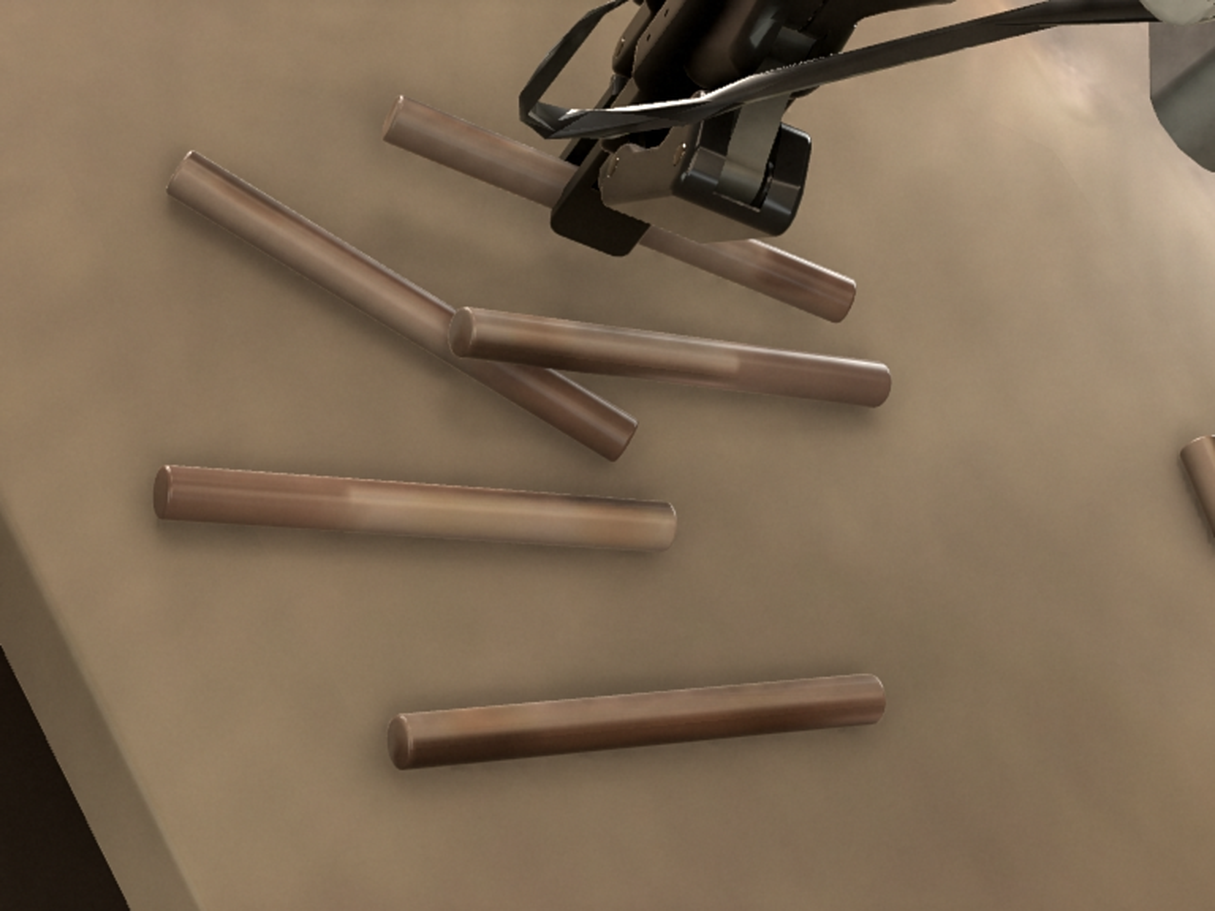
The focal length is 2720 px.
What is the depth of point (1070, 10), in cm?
54.2
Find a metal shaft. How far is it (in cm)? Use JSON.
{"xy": [529, 163], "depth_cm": 65.7}
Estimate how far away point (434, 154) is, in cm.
65.2
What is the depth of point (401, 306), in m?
0.644
